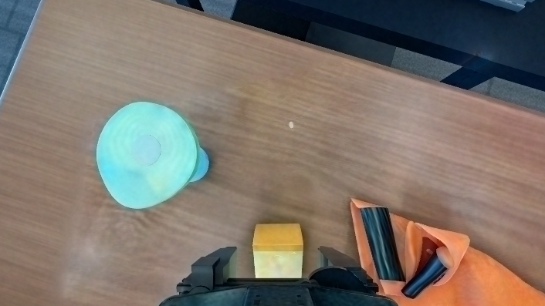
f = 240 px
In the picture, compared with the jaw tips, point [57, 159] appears higher.
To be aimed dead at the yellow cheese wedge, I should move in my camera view up.
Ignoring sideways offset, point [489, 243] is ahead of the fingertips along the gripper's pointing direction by 0.04 m.
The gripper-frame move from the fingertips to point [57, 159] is 0.19 m to the left, 0.08 m up and 0.04 m forward.
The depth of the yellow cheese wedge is 0.18 m.
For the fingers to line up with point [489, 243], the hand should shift 0.18 m to the right.
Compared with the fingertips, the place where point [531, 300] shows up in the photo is lower.
